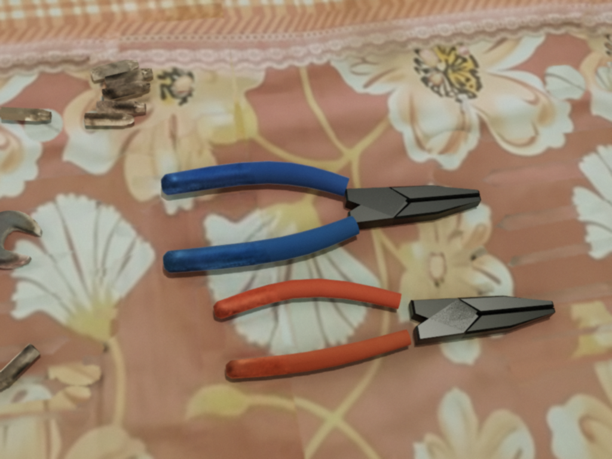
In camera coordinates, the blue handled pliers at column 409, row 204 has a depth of 0.39 m.
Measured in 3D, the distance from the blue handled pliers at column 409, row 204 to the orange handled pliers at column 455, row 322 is 0.06 m.
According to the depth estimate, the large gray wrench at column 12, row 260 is 0.37 m from the camera.
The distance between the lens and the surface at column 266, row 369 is 0.35 m.
